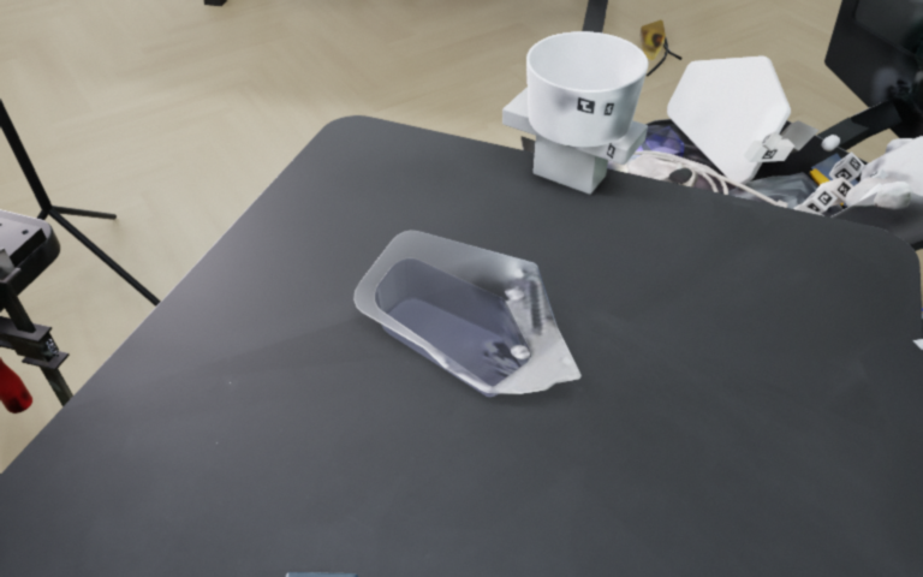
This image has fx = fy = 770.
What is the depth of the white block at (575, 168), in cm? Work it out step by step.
Physical size: about 8.2 cm
Edge pixels: (534, 155), (603, 178)
Apparent size = sqrt((603 - 534)^2 + (178 - 155)^2) = 73 px
Distance from the camera = focal length * physical size / apparent size = 770 * 8.2 / 73 = 86.5 cm
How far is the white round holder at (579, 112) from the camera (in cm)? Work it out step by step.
Physical size: about 11.4 cm
Edge pixels: (527, 88), (641, 88)
Apparent size = 641 - 527 = 114 px
Distance from the camera = focal length * physical size / apparent size = 770 * 11.4 / 114 = 77.0 cm
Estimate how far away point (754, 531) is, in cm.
57.9
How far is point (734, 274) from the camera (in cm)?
77.6
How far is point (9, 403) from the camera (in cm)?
77.8
